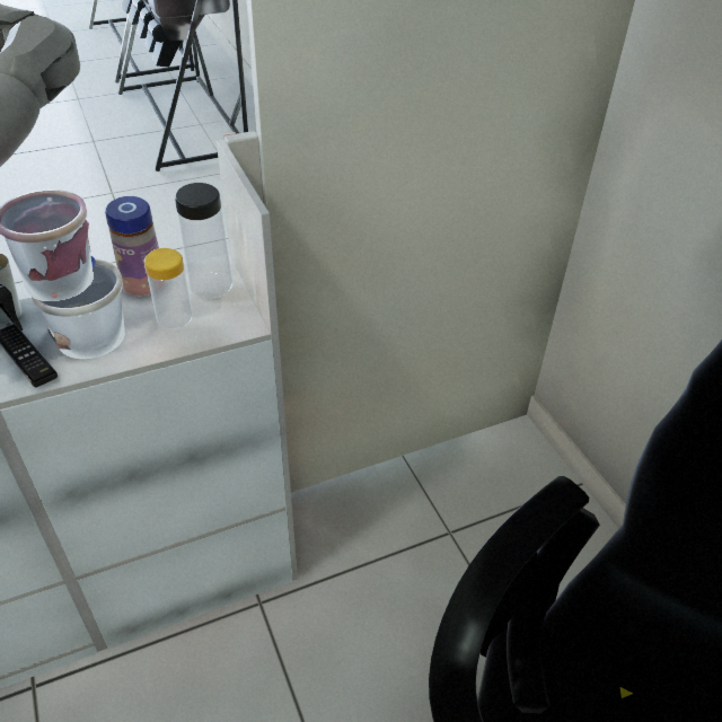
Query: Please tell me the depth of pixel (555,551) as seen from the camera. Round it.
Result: 1.3 m.
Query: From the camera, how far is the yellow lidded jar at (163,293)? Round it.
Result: 1.3 m.
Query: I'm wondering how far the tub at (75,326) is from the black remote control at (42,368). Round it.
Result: 0.1 m.
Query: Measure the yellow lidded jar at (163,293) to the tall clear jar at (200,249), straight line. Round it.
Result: 0.1 m.
